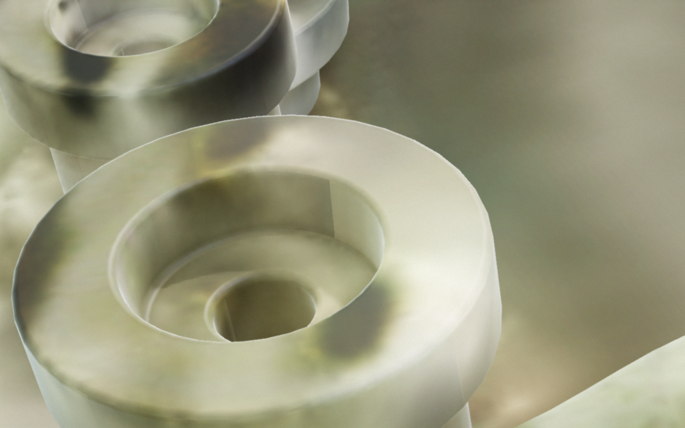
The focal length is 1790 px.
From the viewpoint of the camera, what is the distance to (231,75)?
1.478ft

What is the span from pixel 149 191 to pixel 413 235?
63mm

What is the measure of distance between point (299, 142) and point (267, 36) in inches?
2.57

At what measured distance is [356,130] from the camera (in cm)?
40.0

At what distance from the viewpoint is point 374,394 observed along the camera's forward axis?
337 mm

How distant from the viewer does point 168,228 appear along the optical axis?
1.290ft

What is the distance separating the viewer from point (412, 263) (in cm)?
36.1

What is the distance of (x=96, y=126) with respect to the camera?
450mm

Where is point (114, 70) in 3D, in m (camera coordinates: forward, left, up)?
(0.450, 0.057, 0.036)

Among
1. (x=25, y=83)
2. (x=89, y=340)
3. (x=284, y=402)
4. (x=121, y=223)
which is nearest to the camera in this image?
(x=284, y=402)

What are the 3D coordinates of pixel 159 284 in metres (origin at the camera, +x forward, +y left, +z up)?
(0.393, 0.040, -0.016)

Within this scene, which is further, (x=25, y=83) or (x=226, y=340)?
(x=25, y=83)

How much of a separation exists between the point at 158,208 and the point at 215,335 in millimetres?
32

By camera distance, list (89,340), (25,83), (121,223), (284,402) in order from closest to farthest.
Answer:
(284,402) → (89,340) → (121,223) → (25,83)

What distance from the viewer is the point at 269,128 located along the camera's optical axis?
15.97 inches

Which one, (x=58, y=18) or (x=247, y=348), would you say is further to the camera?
(x=58, y=18)

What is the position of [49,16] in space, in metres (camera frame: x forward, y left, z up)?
(0.473, 0.078, 0.052)

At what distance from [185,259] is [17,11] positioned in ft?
0.37

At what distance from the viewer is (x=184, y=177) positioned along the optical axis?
395 millimetres

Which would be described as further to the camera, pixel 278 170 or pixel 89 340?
pixel 278 170

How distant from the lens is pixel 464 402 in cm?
35.8

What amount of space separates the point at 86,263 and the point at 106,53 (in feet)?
0.40

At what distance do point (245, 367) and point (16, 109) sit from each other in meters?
0.15
